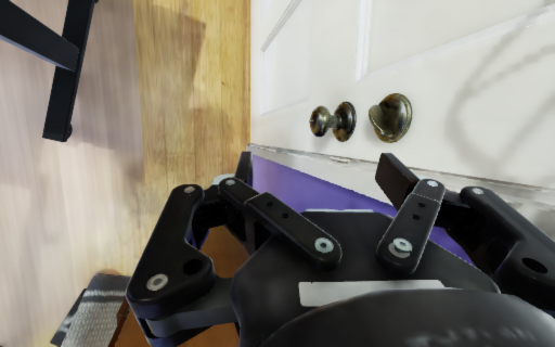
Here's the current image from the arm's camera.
how much do i slide the jaws over and up or down so they're lined up on the spot at pixel x=493, y=4
[centimeters]
Answer: right 17.2; up 10.1
Is the spot at pixel x=465, y=114 to the gripper's left or to its right?
Answer: right
fingertips—the spot at pixel x=504, y=85 distance, in centimeters? Leave out the unit.
Answer: 17.6
In the direction the gripper is pointing, how far off is the spot at pixel x=465, y=114, in centimeters? Leave out the unit.
Answer: 6.4
What's the approach-axis offset to the spot at pixel x=493, y=4 from the fingertips, in centimeters? Leave out the unit.
Answer: 10.2
